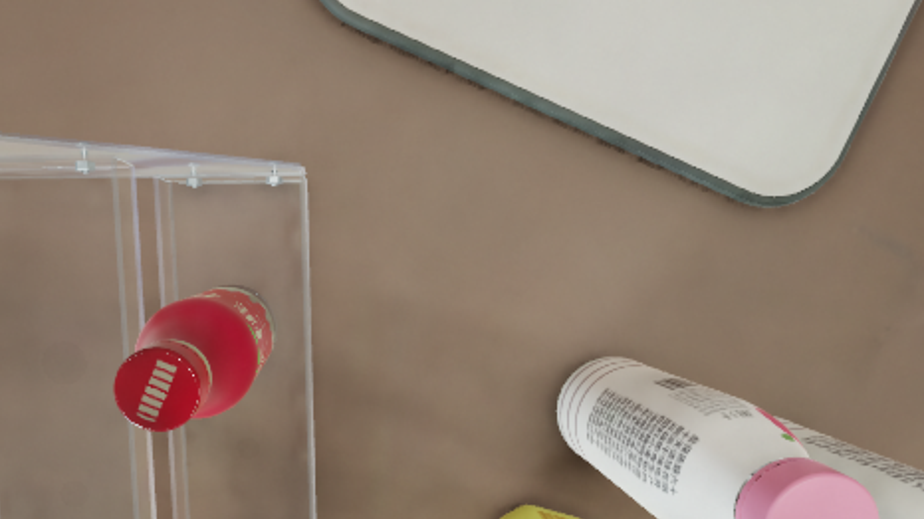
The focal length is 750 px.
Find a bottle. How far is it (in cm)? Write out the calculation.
Pixel: (641, 450)
Endpoints: (636, 500), (707, 386)
Size in the image = √((707 − 636)² + (500 − 386)²) = 134 px
Actual size ≈ 5.8 cm
Distance from the camera = focal length × actual size ÷ size in the image = 750 × 5.8 ÷ 134 = 32.5 cm
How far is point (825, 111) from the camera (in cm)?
40.6
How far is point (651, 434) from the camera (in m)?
0.308
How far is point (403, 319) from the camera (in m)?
0.425
